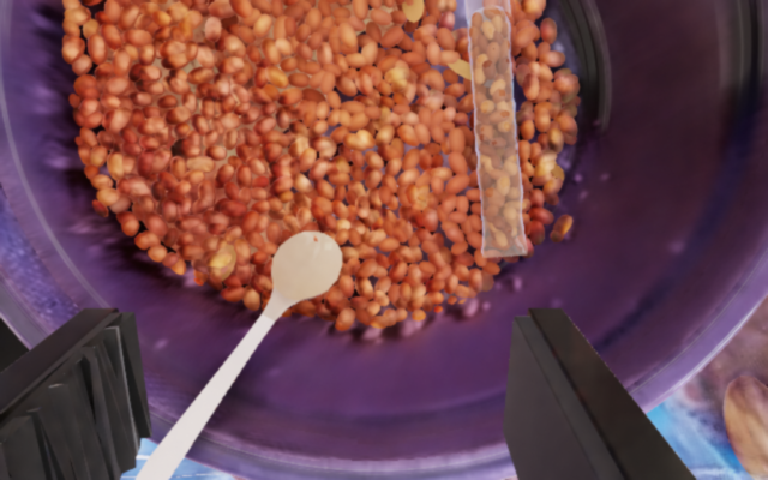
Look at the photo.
alignment offset from the tool axis to the peanuts near (166,150): Left by 94 mm / up by 18 mm
finger alignment to the clear bag near (502,178): Right by 71 mm / up by 4 mm
forward reach from fingertips to the peanuts near (166,150): 159 mm
the peanut near (223,12) lateral side relative to the gripper: Left
the clear bag near (502,178) forward separation from the jaw tips along the gripper's pointing direction: 162 mm
three-part end effector move to the surface at (754,120): Right by 161 mm / up by 36 mm / forward by 121 mm
